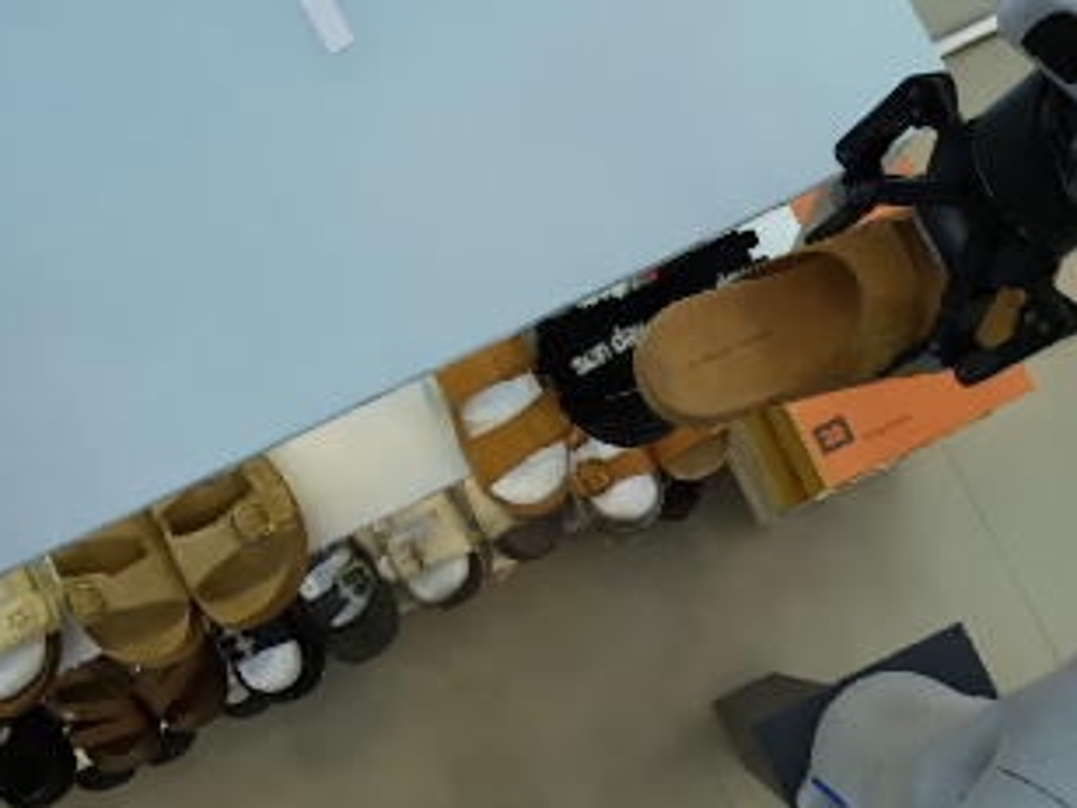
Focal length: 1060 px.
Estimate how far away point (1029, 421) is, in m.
1.807
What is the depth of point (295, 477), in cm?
92.9
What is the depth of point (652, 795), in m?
1.740
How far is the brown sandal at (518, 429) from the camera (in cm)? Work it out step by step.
Real size ≈ 9.0 cm
Edges: (462, 456), (559, 410)
Apparent size = √((559 − 462)² + (456 − 410)²) = 107 px
Depth = focal length × real size / apparent size = 1060 × 9.0 / 107 = 89.2 cm
